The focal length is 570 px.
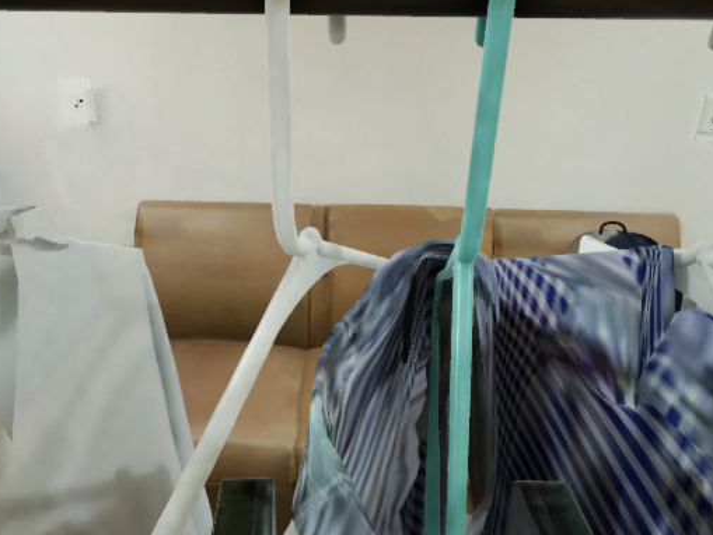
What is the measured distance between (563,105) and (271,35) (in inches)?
75.15

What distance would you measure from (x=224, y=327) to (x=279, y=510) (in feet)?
2.04

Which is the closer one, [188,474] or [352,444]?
[188,474]

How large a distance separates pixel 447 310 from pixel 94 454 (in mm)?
251

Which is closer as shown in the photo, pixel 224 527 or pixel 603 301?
pixel 224 527

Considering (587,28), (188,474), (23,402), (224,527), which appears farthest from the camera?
(587,28)

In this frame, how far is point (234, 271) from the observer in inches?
71.80

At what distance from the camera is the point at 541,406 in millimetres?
328

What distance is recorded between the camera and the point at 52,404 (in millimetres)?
273

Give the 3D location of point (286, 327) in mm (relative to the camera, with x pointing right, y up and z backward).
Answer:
(-234, -197, -1867)

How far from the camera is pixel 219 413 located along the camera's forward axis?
16.4 cm

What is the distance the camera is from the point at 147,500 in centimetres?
41.7

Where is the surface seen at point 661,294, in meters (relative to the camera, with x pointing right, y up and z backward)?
(0.115, -0.010, -0.223)

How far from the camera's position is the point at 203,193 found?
1.98 m

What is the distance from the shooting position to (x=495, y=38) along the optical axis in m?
0.16

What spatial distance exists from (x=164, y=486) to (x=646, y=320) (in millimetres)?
378

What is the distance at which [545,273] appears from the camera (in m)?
0.33

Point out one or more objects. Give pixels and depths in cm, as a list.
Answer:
- teal clothes hanger [495,24]: 15.5 cm
